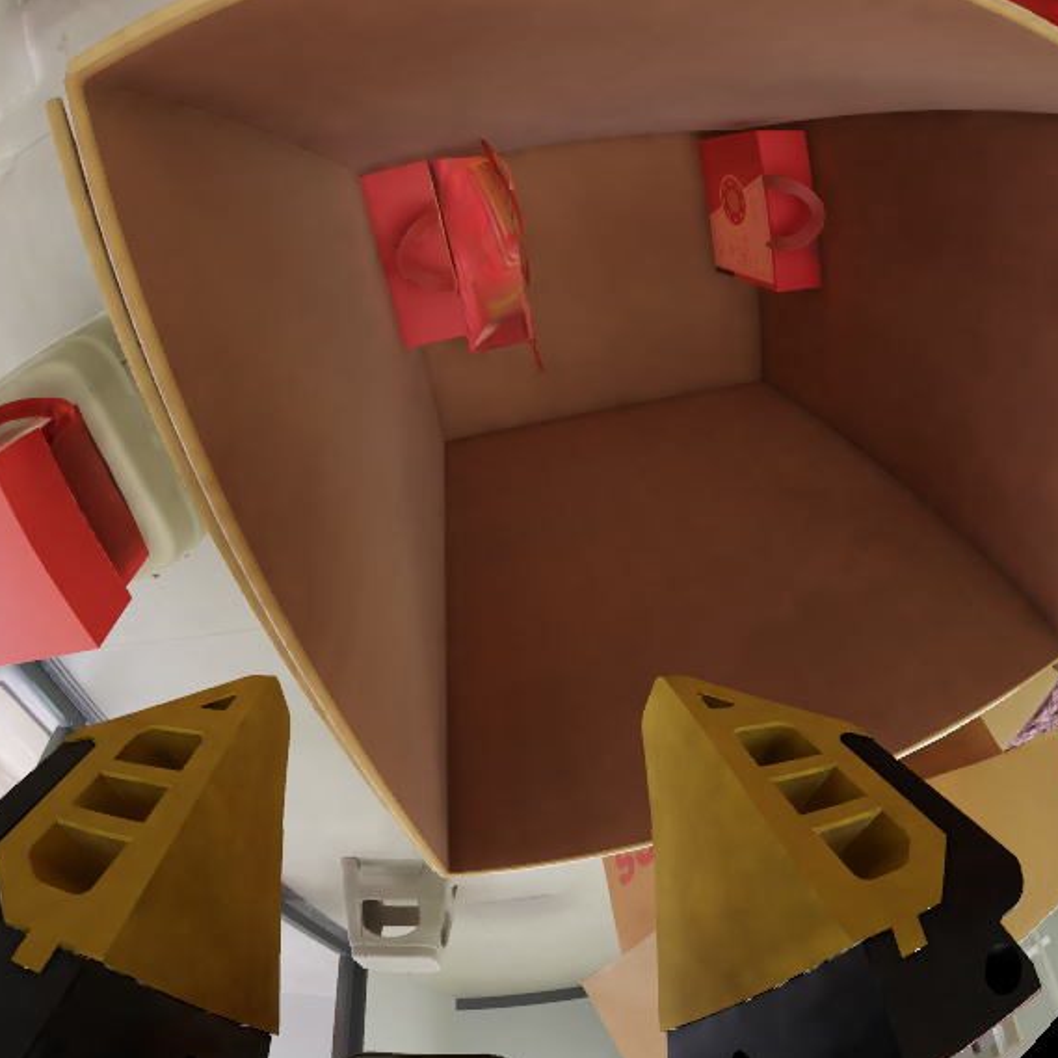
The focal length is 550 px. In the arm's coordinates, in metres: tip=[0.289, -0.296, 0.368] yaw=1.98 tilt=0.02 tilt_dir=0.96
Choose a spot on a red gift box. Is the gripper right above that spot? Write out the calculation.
Red gift box: pixel (45, 568)
Where the gripper would land: (449, 300)
Error right in the image ≈ -0.250 m
Error up in the image ≈ -0.092 m
Image right, in the arm's axes = (cos(yaw), sin(yaw)) = (cos(1.98), sin(1.98)) = (-0.398, 0.917)
Image up, in the arm's axes = (-sin(yaw), cos(yaw)) = (-0.917, -0.398)
Move = error right * image right + error up * image up = -0.250 * (-0.398, 0.917) + (-0.092) * (-0.917, -0.398) = (0.184, -0.193) m
Goal = tip + move = (0.289, -0.296) + (0.184, -0.193) = (0.473, -0.489) m
Distance to move = sqrt(0.184^2 + (-0.193)^2) = 0.267 m
Lined up (within 0.02 m)? 0.267 >= 0.02, so no
